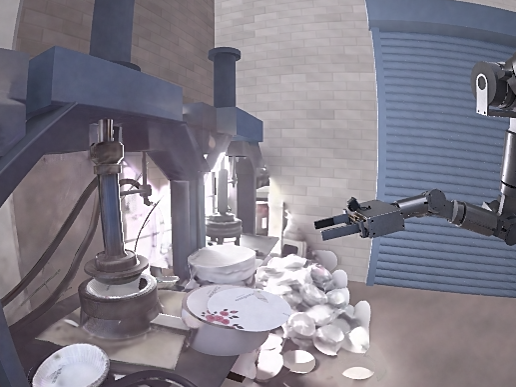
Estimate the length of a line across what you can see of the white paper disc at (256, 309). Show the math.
Real size: about 19.2 cm
Edges: (207, 305), (291, 313)
Size in pixels = sqrt((291 - 207)^2 + (313 - 305)^2) = 84 px
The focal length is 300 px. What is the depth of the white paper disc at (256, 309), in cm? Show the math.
Distance from the camera = focal length * real size / size in pixels = 300 * 19.2 / 84 = 68.6 cm
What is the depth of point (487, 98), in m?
0.435
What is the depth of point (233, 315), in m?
0.624
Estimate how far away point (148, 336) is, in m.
0.625
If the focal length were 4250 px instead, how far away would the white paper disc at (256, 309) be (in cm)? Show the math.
Distance from the camera = focal length * real size / size in pixels = 4250 * 19.2 / 84 = 971.4 cm
